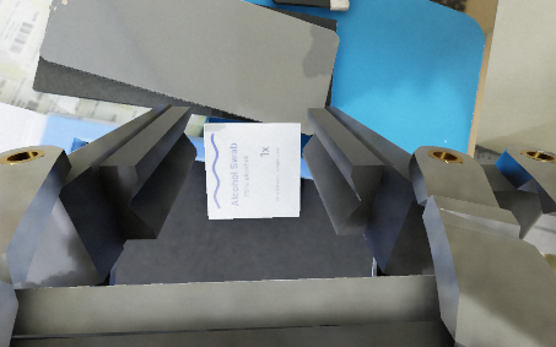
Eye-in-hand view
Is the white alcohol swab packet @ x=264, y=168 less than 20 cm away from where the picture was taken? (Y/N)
Y
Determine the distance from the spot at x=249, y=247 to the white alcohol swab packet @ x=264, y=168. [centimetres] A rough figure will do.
about 5 cm
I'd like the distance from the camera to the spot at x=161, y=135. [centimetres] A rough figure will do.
about 7 cm
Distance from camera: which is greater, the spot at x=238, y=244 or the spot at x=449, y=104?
the spot at x=449, y=104
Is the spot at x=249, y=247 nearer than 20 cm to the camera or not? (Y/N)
Y
